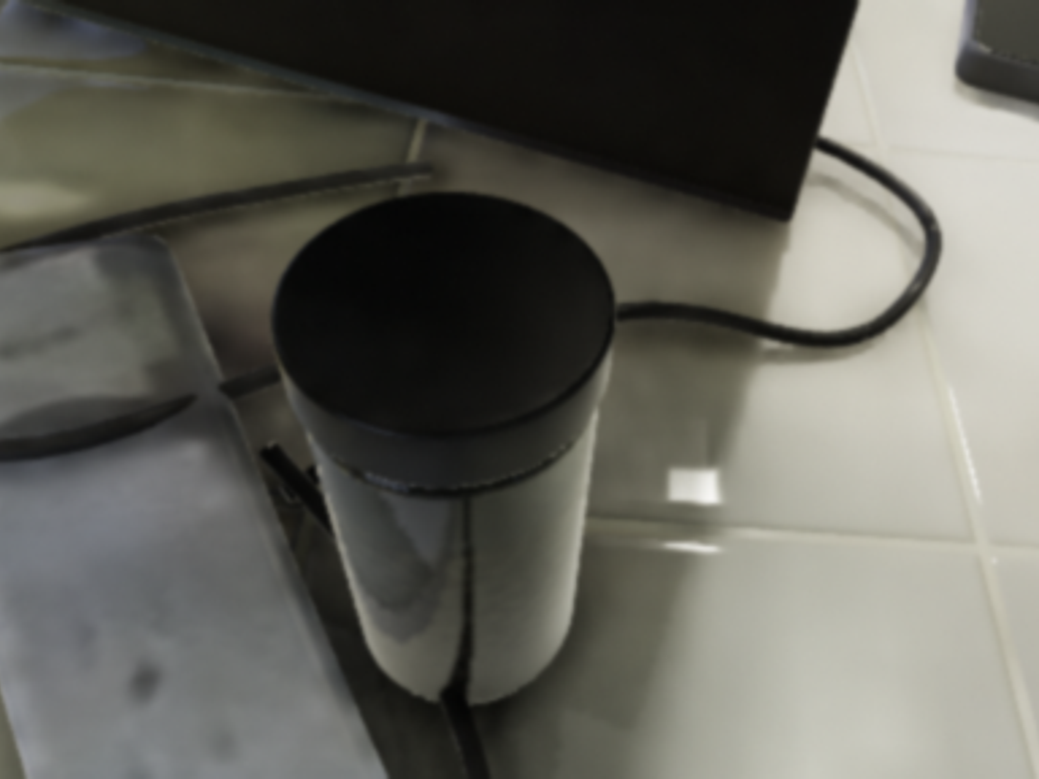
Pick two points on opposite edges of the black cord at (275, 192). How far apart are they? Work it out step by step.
Real size: about 10.7 cm
Endpoints: (22, 241), (432, 163)
Size in pixels = sqrt((432 - 22)^2 + (241 - 163)^2) = 417 px
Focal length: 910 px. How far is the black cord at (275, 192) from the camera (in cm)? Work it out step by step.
Depth = focal length * real size / size in pixels = 910 * 10.7 / 417 = 23.4 cm
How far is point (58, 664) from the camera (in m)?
0.149
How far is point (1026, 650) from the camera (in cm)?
19.5
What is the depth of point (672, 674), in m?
0.184
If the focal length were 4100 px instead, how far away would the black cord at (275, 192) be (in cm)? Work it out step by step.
Depth = focal length * real size / size in pixels = 4100 * 10.7 / 417 = 105.2 cm
